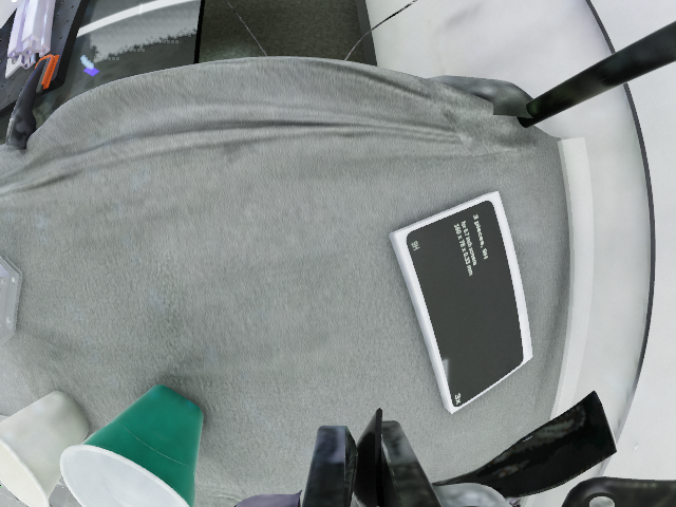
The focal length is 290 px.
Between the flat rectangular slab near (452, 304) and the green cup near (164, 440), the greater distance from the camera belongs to the flat rectangular slab.
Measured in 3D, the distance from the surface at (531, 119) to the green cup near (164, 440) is 438 mm.
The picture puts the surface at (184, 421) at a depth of 180 mm.
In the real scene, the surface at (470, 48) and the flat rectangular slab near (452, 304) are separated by 496 mm, point to point.
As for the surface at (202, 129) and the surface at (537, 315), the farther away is the surface at (537, 315).
